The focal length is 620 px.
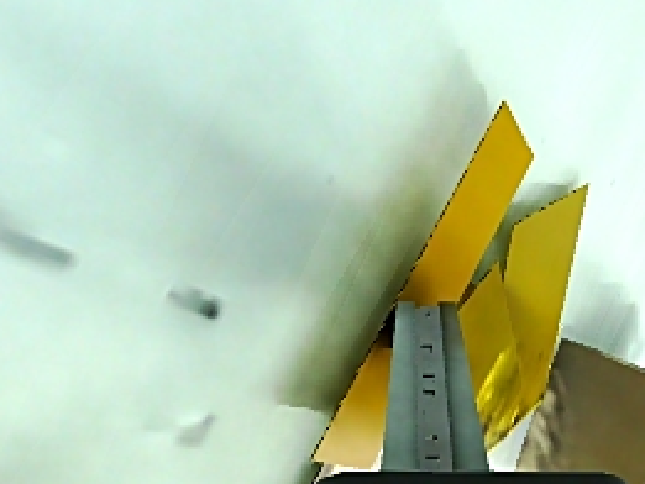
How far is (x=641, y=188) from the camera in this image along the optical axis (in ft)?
0.903

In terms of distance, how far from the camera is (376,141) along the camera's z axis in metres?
0.131

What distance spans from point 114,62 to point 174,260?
0.032 meters

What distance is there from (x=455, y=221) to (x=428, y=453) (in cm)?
5.7

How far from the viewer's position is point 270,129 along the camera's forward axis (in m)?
0.110

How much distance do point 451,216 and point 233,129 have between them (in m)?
0.051

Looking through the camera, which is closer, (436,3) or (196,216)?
(196,216)

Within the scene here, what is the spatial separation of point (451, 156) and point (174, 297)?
0.078 metres

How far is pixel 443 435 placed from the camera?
0.315ft

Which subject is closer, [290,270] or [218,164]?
[218,164]

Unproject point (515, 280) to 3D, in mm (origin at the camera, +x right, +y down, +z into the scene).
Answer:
(61, 12, 189)

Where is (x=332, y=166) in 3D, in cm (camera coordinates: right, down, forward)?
(0.3, -1.5, 12.4)

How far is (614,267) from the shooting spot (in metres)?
0.285

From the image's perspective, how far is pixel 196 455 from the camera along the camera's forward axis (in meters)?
0.124

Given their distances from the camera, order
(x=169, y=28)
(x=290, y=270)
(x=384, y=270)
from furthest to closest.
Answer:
(x=384, y=270), (x=290, y=270), (x=169, y=28)

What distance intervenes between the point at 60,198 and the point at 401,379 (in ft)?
0.197

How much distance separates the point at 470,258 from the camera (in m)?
0.144

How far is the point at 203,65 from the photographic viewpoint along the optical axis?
0.098m

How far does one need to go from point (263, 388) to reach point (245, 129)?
0.180ft

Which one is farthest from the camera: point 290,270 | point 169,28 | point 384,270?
point 384,270

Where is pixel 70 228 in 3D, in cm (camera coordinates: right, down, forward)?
(-3.4, -0.2, 9.2)

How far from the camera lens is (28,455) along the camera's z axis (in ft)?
0.323
